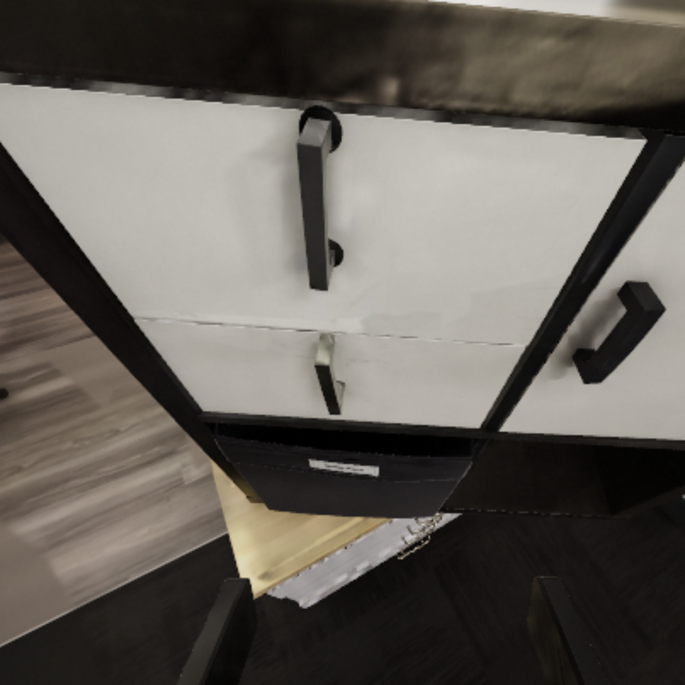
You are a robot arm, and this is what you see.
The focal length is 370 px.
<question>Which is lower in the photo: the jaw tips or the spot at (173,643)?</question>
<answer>the spot at (173,643)</answer>
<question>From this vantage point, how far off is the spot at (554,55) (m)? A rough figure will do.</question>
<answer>0.15 m</answer>
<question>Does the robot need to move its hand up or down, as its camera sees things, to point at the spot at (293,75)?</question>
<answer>up</answer>
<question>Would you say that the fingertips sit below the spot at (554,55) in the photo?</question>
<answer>yes</answer>
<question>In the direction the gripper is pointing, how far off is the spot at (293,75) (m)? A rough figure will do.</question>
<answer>0.09 m</answer>
